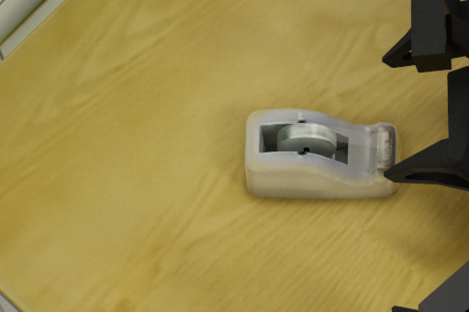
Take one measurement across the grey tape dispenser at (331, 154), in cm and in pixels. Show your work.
Actual size ≈ 11.7 cm
Opposite edges: (245, 151), (400, 157)
Size in pixels = √((400 − 245)² + (157 − 151)²) = 155 px
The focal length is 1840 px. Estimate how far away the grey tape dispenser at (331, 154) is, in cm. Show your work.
Distance from the camera = focal length × actual size / size in pixels = 1840 × 11.7 / 155 = 138.9 cm
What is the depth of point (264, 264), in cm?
139.2
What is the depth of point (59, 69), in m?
1.471
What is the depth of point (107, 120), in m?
1.450
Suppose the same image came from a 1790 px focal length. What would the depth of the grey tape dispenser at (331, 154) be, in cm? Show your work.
Distance from the camera = focal length × actual size / size in pixels = 1790 × 11.7 / 155 = 135.1 cm
